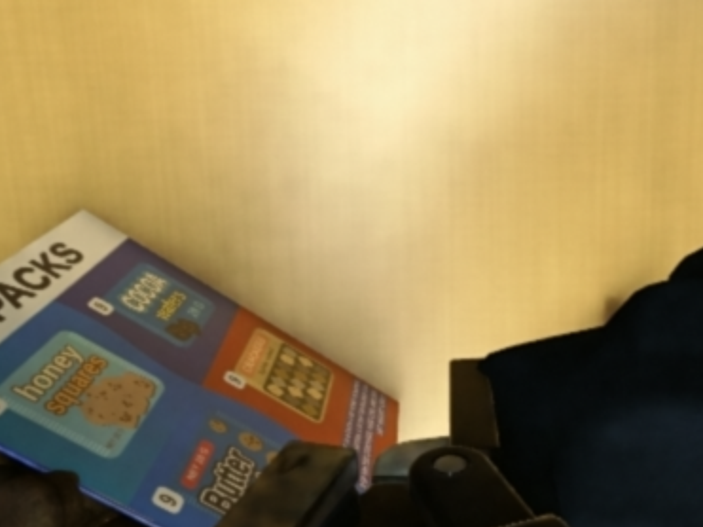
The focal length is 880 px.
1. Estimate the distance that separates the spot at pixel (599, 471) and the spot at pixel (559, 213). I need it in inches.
A straight line from the spot at pixel (599, 471) to the spot at pixel (559, 213) would be 16.1 inches long.
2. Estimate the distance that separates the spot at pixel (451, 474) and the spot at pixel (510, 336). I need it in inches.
A straight line from the spot at pixel (451, 474) to the spot at pixel (510, 336) would be 17.7 inches long.
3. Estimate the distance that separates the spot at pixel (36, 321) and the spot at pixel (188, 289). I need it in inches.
A straight line from the spot at pixel (36, 321) to the spot at pixel (188, 289) would be 4.9 inches long.
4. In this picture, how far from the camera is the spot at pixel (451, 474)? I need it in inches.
The camera is separated from the spot at pixel (451, 474) by 4.7 inches.
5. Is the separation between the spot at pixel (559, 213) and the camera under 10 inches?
No.
